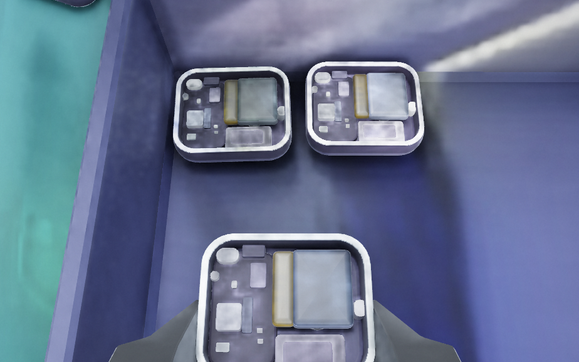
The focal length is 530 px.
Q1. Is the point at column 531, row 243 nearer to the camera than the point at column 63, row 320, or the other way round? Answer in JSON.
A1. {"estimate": "point at column 63, row 320"}

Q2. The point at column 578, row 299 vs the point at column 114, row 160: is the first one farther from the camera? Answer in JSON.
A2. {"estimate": true}

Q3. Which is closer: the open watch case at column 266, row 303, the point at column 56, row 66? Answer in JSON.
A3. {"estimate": "open watch case at column 266, row 303"}

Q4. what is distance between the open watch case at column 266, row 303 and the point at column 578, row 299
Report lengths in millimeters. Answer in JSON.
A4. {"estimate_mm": 118}

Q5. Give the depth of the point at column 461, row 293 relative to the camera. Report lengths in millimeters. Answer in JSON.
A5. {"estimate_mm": 188}

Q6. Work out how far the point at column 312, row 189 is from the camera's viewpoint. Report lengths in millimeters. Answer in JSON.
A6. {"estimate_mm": 204}

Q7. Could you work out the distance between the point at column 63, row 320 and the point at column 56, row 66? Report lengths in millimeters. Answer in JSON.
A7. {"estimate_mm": 138}

